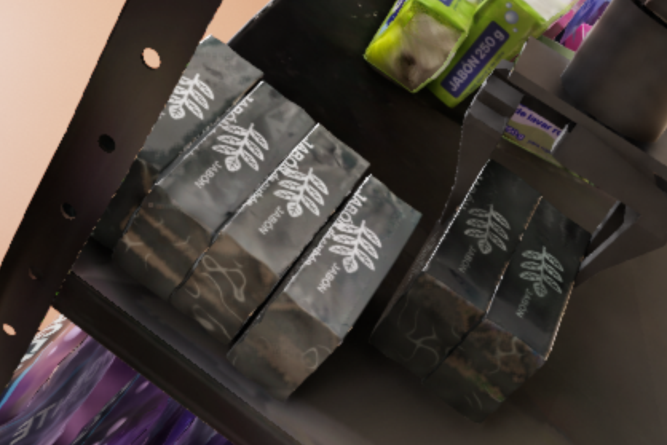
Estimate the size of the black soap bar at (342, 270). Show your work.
Real span: about 11.4 cm
Edge pixels: (257, 384), (397, 197)
Apparent span = sqrt((397 - 257)^2 + (384 - 197)^2) = 234 px
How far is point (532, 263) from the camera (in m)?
0.546
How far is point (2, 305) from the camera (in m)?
0.531
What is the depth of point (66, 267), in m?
0.496
